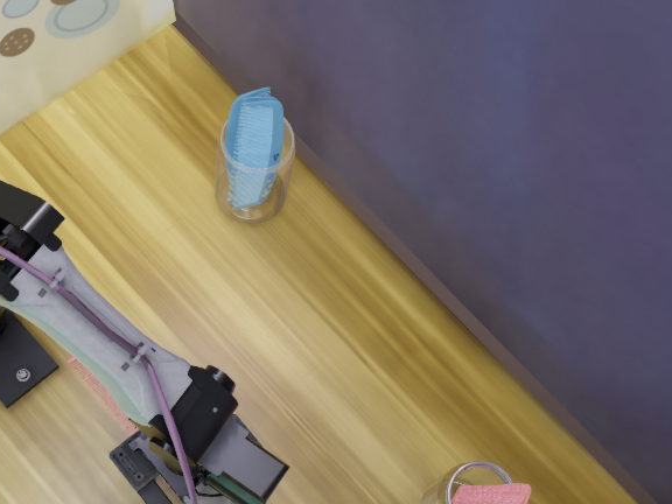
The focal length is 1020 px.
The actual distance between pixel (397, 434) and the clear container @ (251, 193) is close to 0.34 m.
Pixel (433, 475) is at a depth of 1.21 m.
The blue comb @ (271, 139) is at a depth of 1.21 m.
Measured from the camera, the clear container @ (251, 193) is 1.20 m away.
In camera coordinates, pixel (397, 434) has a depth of 1.23 m.
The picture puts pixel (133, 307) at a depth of 1.24 m.
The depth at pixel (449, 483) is 1.08 m.
